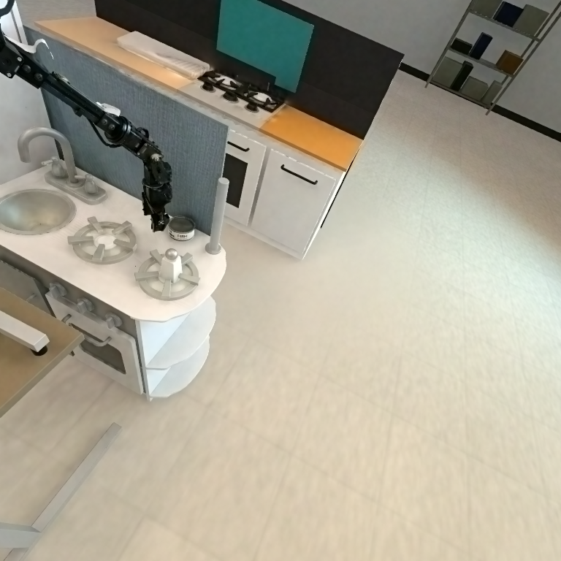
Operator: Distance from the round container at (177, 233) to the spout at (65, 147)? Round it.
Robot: about 12 inches
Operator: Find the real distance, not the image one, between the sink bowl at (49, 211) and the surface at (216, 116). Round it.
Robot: about 30 inches
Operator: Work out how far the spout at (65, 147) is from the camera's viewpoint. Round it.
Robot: about 28 inches
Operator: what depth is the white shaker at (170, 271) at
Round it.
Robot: about 26 inches
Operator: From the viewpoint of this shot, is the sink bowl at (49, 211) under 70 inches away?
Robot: yes
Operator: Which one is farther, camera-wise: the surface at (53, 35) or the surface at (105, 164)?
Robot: the surface at (53, 35)
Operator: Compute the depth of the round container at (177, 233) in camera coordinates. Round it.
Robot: about 30 inches
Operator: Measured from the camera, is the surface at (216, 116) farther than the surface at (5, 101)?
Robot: yes
